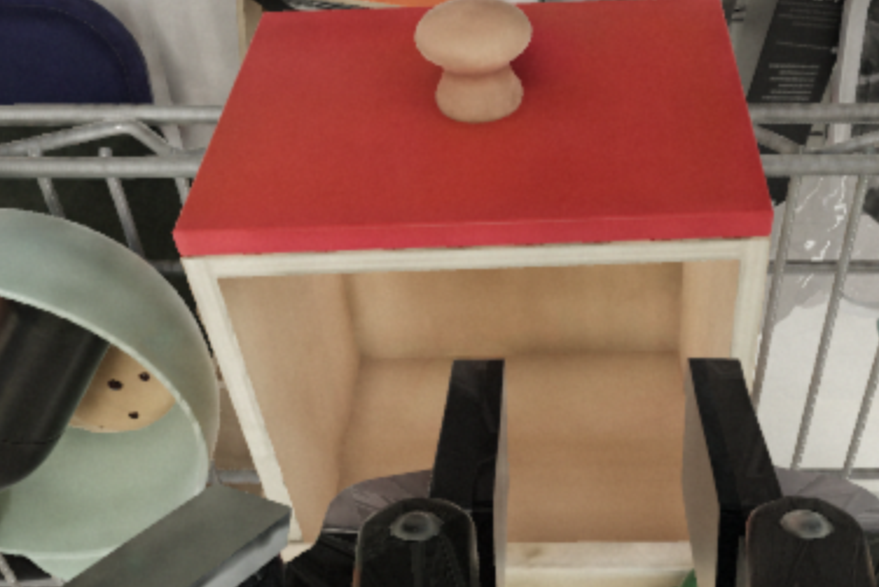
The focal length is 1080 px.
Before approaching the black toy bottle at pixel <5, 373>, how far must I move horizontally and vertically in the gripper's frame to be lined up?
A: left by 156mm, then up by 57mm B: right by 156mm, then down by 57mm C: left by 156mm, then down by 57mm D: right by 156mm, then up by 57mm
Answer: C
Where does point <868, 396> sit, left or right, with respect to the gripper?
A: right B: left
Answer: A
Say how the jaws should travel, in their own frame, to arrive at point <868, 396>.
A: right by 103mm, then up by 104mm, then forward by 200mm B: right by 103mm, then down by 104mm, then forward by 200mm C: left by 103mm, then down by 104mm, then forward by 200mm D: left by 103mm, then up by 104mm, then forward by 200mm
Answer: B
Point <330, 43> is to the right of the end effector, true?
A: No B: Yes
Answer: A
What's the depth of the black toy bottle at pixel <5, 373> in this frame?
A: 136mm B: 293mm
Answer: B
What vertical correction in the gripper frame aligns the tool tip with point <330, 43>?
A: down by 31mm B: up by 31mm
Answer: B
